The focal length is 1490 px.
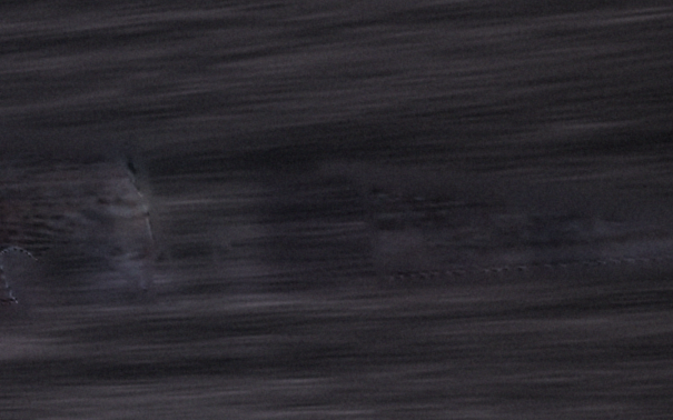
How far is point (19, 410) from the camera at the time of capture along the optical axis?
0.743 meters

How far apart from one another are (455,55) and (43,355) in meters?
0.258

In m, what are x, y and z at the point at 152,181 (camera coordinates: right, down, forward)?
(-0.082, -0.013, 0.668)

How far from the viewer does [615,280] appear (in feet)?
2.115

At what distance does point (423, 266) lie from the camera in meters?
0.660

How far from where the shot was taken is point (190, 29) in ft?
2.069

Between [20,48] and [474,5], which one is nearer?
[474,5]

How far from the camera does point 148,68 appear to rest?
64.3 cm

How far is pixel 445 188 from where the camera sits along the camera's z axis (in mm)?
641

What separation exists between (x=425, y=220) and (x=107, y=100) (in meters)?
0.149

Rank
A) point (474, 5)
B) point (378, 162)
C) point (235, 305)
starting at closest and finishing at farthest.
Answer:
point (474, 5)
point (378, 162)
point (235, 305)

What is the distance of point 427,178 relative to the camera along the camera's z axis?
25.21 inches

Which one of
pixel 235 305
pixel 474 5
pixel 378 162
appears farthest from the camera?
pixel 235 305

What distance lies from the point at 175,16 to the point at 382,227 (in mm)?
128

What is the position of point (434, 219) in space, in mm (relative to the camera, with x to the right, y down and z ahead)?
(43, 4, 649)

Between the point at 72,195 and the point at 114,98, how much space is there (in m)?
0.055

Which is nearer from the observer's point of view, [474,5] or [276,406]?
[474,5]

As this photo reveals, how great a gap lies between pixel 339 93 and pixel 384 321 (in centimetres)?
11.2

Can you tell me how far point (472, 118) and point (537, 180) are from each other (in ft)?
0.128

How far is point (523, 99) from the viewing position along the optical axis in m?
0.615

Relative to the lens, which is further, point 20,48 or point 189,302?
point 189,302

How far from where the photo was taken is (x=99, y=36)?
0.641m

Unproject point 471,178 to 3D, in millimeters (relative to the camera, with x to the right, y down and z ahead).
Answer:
(57, -14, 636)
